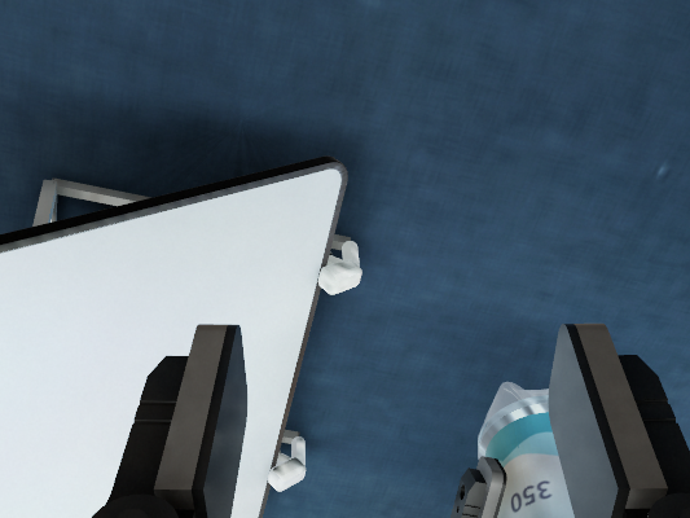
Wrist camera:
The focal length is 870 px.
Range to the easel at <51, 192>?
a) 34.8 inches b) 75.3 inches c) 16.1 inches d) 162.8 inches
c)
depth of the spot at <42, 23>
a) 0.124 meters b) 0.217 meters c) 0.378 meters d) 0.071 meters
c)
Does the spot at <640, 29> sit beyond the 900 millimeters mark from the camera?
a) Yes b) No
b)
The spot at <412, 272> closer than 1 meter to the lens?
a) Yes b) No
a)
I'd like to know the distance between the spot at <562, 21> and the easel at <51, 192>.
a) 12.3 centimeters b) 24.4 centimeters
b)
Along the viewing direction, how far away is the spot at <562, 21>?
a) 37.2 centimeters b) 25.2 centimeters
a)
